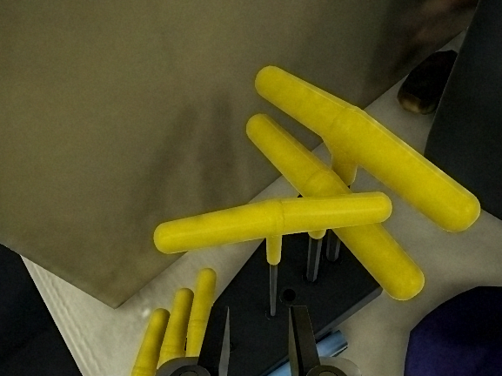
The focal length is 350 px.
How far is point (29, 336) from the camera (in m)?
1.20
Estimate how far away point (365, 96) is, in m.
0.42
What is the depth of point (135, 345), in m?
0.31
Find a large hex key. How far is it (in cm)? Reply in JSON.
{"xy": [449, 207], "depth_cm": 13.5}
